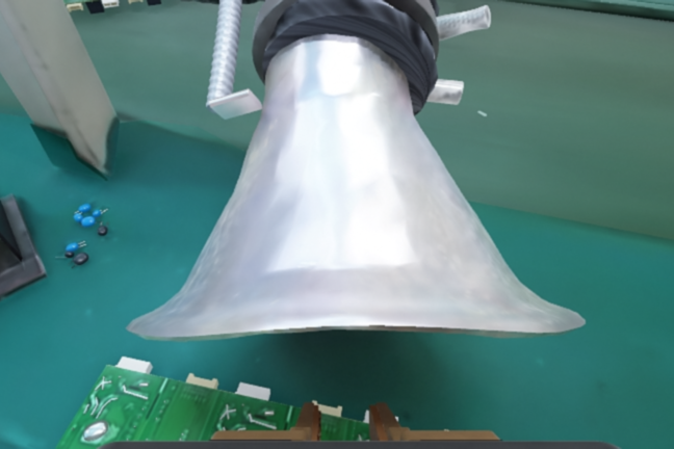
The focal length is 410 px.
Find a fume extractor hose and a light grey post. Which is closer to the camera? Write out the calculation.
Fume extractor hose: pixel (358, 216), depth ~ 13.0 cm
Light grey post: pixel (34, 41), depth ~ 24.5 cm
Comparison: 13.0 < 24.5
Answer: fume extractor hose
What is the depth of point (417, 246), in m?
0.126
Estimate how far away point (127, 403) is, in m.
0.216
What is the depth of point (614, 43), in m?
0.492
